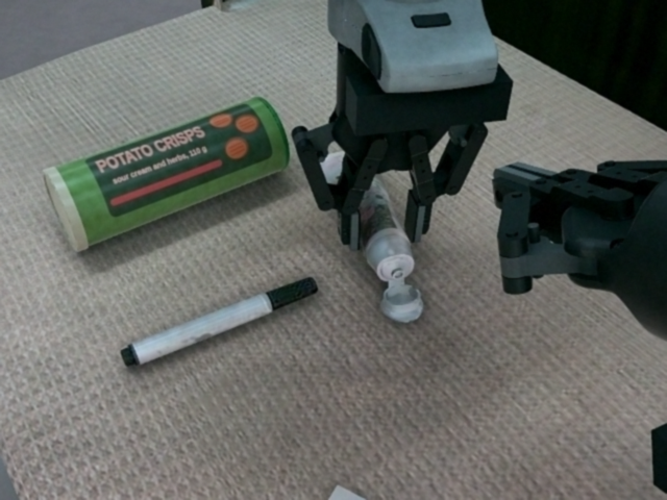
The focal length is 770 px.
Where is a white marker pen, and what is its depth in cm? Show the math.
Pixel: (225, 316)
Edge pixels: (122, 359), (270, 302)
Apparent size = sqrt((270 - 122)^2 + (359 - 302)^2) = 159 px
True size ≈ 10.8 cm
Depth = focal length * true size / apparent size = 770 * 10.8 / 159 = 52.3 cm
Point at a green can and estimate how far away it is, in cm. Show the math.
Pixel: (102, 206)
Edge pixels: (75, 205), (282, 126)
Apparent size = sqrt((282 - 75)^2 + (205 - 126)^2) = 222 px
True size ≈ 17.4 cm
Depth = focal length * true size / apparent size = 770 * 17.4 / 222 = 60.4 cm
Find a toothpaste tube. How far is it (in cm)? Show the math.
Pixel: (386, 227)
Edge pixels: (364, 256), (409, 242)
Apparent size = sqrt((409 - 364)^2 + (256 - 242)^2) = 47 px
True size ≈ 3.4 cm
Depth = focal length * true size / apparent size = 770 * 3.4 / 47 = 55.7 cm
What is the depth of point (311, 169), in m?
0.52
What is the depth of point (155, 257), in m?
0.60
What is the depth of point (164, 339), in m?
0.52
